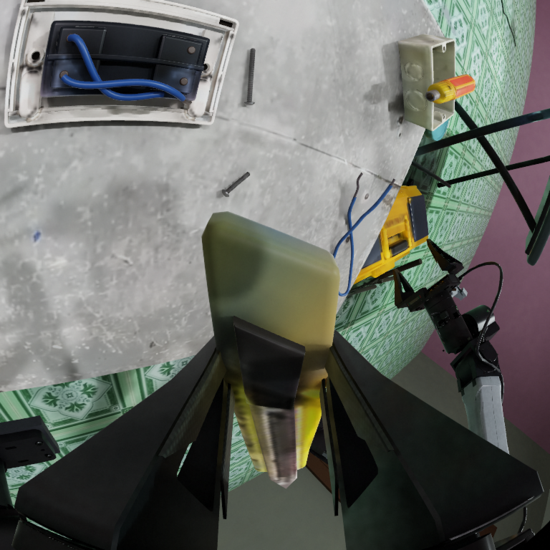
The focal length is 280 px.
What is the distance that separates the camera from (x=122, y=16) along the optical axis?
85 millimetres

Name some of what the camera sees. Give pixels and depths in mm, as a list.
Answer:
- small screw [250,87]: 153 mm
- blue wires [379,200]: 274 mm
- electrical switch faceplate [160,40]: 92 mm
- yellow orange screwdriver [453,92]: 196 mm
- yellow utility knife [280,387]: 86 mm

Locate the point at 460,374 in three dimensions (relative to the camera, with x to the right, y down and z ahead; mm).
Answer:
(327, 176, 406)

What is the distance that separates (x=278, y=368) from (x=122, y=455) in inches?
2.04

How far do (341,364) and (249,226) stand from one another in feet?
0.14

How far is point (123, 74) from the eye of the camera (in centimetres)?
9.4

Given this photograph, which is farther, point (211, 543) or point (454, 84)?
point (454, 84)

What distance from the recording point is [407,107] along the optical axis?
25.4 cm

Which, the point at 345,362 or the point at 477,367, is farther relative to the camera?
the point at 477,367

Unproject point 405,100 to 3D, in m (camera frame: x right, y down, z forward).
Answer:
(0.143, -0.191, 0.249)

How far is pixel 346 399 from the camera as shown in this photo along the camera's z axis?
0.205 feet

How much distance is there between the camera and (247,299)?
2.83 inches

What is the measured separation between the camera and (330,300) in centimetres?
7.3

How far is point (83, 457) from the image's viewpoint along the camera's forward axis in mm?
34

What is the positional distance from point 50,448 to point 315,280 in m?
0.35

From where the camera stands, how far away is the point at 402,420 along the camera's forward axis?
4.5 cm

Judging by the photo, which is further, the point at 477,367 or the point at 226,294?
the point at 477,367

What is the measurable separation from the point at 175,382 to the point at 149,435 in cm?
2.0
